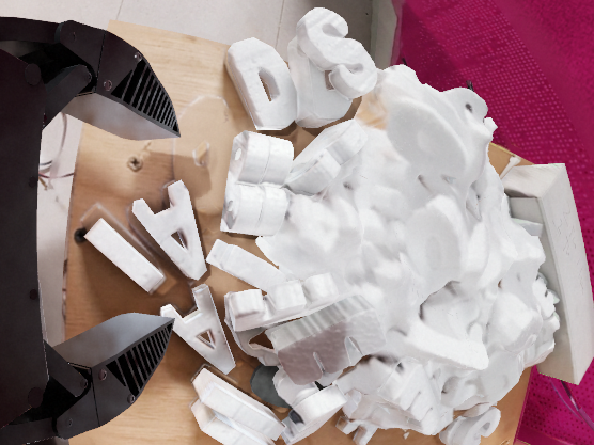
Seen from the camera, of the white block letter seen at (163, 225) and point (460, 216) the further one is point (460, 216).
Seen from the camera, of point (451, 388) and point (194, 297) the further one is point (451, 388).
Seen from the camera, of point (378, 126) and point (58, 384) the further one is point (378, 126).
